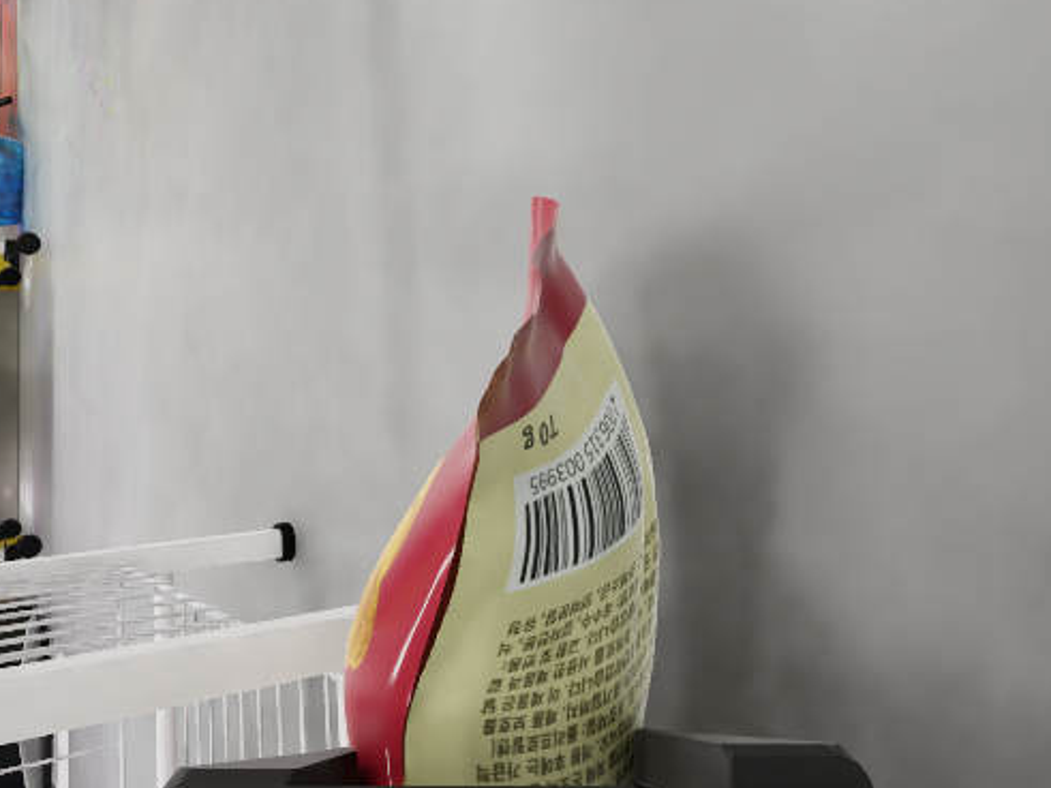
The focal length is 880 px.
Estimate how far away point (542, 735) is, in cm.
16.2
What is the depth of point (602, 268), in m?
0.277
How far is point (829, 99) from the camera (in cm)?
20.8
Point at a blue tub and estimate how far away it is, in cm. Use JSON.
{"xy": [9, 168], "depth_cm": 177.0}
